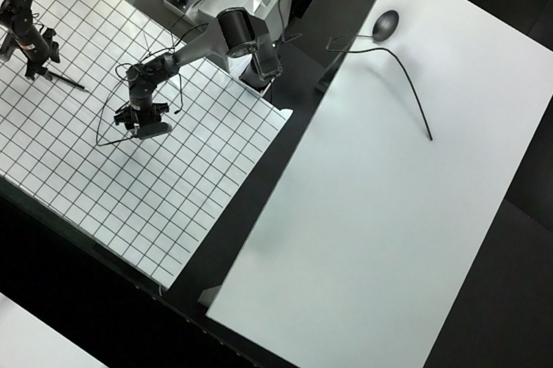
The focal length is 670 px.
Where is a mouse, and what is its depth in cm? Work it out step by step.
Location: (380, 26)
Edges: (375, 41), (395, 10)
Span in pixels = √((395 - 375)² + (41 - 10)²) = 37 px
True span ≈ 10.6 cm
Distance = focal length × true span / span in pixels = 670 × 10.6 / 37 = 191.9 cm
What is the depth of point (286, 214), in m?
1.866
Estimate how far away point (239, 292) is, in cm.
182.6
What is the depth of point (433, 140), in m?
1.946
